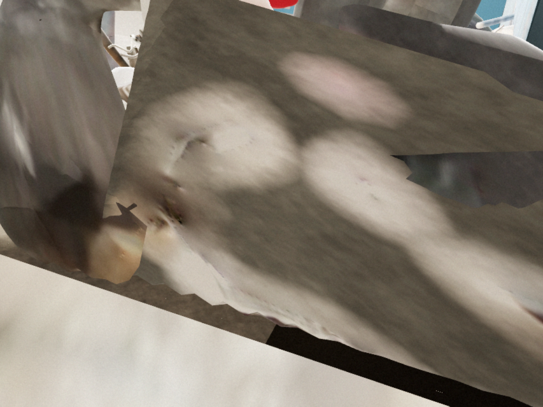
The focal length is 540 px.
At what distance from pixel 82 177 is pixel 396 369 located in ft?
1.586

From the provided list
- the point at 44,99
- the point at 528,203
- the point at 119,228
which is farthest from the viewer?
the point at 44,99

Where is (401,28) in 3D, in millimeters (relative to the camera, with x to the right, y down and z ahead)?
(128, -172, 533)

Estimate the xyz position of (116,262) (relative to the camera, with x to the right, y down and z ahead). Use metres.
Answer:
(-0.210, 0.080, 0.729)

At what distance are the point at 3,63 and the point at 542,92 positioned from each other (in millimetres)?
740

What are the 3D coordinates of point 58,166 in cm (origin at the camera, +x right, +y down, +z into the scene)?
(-29.2, -5.1, 74.0)

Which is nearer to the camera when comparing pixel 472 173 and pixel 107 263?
pixel 472 173

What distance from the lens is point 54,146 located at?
2.467 feet

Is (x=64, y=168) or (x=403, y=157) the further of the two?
(x=64, y=168)

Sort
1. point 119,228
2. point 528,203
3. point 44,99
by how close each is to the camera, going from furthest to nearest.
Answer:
point 44,99
point 119,228
point 528,203

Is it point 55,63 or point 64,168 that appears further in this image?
point 55,63

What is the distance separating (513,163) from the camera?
0.545m

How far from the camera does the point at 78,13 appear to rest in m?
0.835

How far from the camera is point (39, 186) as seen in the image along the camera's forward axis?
762mm

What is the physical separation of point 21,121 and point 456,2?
69.0cm

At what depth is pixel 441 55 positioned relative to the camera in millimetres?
530

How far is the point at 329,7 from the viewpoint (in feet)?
2.152

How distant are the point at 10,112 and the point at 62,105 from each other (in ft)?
0.283

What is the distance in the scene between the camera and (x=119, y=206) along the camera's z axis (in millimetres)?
727

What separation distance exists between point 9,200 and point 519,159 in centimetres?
67.2

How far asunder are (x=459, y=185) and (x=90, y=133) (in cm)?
49.7

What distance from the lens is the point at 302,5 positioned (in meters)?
0.686

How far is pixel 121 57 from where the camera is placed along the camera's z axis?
3.330 ft
